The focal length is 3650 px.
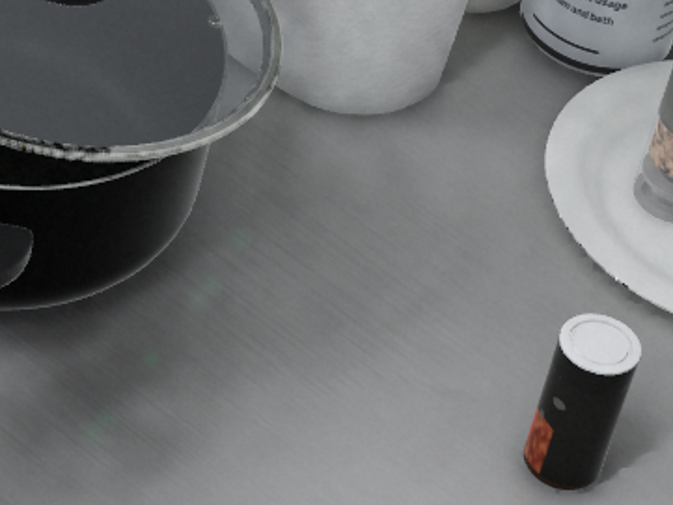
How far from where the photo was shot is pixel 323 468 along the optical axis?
1840 millimetres

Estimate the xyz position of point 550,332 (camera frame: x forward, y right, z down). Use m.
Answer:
(1.944, 0.114, 0.043)

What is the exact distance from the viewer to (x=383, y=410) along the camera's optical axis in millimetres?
1877

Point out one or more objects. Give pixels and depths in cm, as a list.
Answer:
- small spice jar [565, 440]: 183.4 cm

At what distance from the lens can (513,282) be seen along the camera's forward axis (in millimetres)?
1967

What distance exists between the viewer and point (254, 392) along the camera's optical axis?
6.135 ft

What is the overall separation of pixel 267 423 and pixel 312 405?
29 millimetres

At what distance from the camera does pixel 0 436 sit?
181.4 centimetres

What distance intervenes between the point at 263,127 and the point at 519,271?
0.547ft

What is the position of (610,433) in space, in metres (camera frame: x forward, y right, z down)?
(1.839, 0.137, 0.091)

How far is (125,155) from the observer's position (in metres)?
1.806

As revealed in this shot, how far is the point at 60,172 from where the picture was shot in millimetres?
1959

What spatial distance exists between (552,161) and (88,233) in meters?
0.314

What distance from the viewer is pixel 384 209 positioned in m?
1.991
